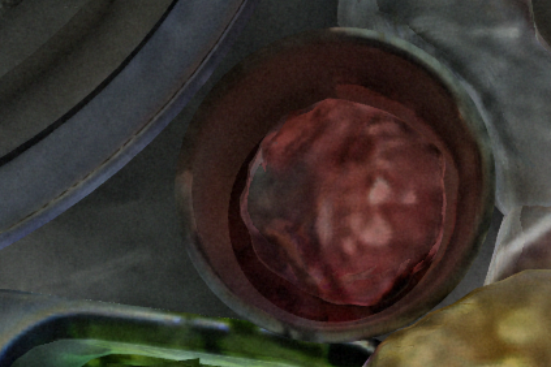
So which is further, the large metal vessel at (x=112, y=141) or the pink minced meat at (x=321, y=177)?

The pink minced meat.

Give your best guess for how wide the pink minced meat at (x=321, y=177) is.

8.4 centimetres.

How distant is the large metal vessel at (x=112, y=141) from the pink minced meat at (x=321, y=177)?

12.0 centimetres.

